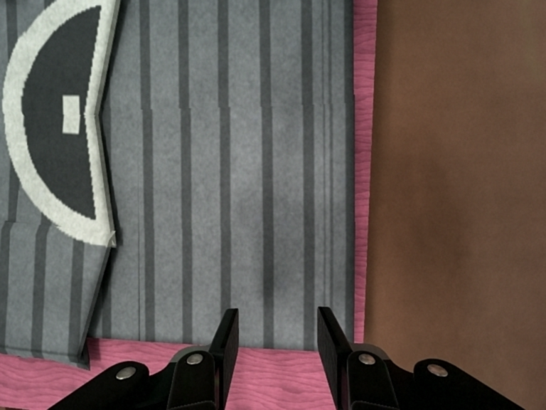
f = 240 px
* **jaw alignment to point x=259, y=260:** 11 millimeters left, 25 millimeters up.
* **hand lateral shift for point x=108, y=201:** 110 millimeters left.
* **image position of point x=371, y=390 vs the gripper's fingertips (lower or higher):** Lower.
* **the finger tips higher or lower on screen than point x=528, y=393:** Higher.
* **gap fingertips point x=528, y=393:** 290 millimeters.
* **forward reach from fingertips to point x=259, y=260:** 32 millimeters.
